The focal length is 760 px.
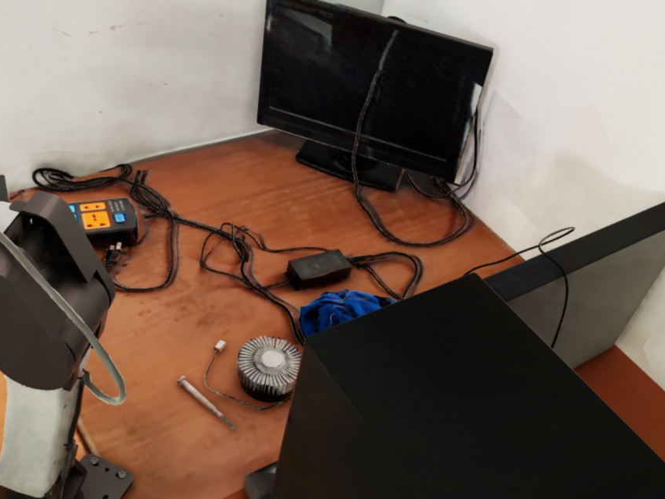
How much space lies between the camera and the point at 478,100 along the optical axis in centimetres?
129.4

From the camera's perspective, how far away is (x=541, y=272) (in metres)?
0.887

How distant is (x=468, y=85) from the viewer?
1.284m

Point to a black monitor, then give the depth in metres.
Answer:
[313,72], 1.355 metres

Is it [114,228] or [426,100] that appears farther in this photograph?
[426,100]

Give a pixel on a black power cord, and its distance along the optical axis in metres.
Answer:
(58, 189), 1.266 metres

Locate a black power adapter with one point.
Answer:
(327, 271)

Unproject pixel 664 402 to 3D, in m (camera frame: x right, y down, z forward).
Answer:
(0.510, 0.235, 1.156)

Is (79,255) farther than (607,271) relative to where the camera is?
No

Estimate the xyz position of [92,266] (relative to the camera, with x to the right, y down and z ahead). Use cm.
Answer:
(-19.1, 1.3, 60.4)

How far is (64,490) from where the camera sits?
2.650ft

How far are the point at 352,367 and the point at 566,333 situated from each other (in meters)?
0.468

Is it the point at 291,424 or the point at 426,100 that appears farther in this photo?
the point at 426,100

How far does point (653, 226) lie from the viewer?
3.269 feet

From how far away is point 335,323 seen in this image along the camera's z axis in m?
1.084

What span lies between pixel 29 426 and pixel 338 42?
34.04 inches

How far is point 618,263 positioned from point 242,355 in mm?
512

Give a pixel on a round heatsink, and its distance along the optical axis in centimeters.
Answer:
[274,382], 100.9 centimeters

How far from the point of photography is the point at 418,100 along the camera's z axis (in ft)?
4.365

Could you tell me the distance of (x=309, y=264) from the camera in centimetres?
121.0

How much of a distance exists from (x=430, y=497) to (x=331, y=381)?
13.6cm
